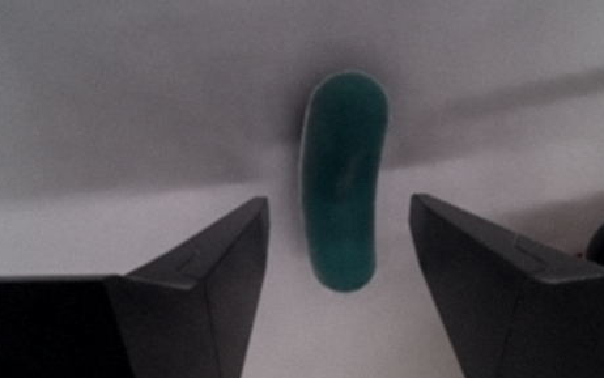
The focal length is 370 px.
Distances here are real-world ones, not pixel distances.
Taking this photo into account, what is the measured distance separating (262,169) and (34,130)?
69 millimetres

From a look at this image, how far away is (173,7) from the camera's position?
0.326 ft

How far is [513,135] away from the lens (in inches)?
5.02

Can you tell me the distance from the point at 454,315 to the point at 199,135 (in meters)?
0.087

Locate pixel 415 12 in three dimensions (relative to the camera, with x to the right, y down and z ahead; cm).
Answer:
(3.2, -5.0, 10.5)

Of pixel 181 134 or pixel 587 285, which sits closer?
pixel 587 285

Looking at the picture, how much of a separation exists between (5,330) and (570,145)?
159mm

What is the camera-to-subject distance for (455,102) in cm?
12.0

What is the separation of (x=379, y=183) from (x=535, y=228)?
0.070 m

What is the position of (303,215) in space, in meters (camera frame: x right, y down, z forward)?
(0.001, 0.008, 0.113)

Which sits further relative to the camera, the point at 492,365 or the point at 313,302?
the point at 313,302

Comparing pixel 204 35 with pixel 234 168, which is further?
pixel 234 168

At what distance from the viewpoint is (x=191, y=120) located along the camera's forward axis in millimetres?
115

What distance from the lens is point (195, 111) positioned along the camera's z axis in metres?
0.114

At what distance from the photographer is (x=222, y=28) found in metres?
0.103

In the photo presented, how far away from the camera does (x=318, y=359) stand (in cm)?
17.7

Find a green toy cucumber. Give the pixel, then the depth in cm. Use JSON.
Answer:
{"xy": [344, 195], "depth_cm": 10.2}

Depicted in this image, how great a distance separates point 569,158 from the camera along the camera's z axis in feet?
0.440
